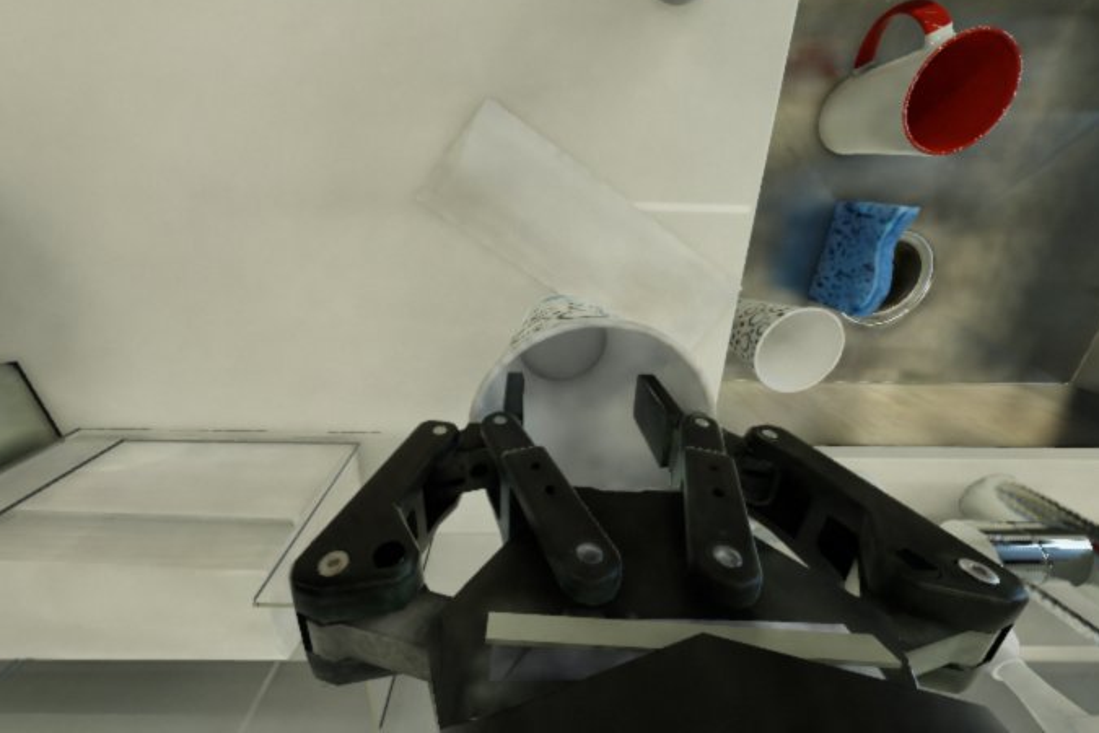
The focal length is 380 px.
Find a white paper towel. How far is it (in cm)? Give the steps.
Location: (531, 201)
Edges: (452, 147), (705, 332)
Span in the image = sqrt((705 - 452)**2 + (332 - 147)**2) = 313 px
True span ~ 23.4 cm
Depth = focal length * true span / span in the image = 380 * 23.4 / 313 = 28.4 cm
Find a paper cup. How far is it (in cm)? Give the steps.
Location: (810, 351)
Edges: (780, 392), (790, 306)
Span in the image = sqrt((790 - 780)**2 + (392 - 306)**2) = 87 px
True span ~ 8.9 cm
Depth = focal length * true span / span in the image = 380 * 8.9 / 87 = 38.9 cm
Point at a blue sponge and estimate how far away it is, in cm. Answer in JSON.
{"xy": [860, 282], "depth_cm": 40.8}
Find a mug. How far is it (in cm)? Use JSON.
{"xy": [950, 100], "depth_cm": 34.8}
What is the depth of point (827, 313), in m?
0.362
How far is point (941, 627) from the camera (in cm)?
7.2
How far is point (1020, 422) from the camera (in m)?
0.414
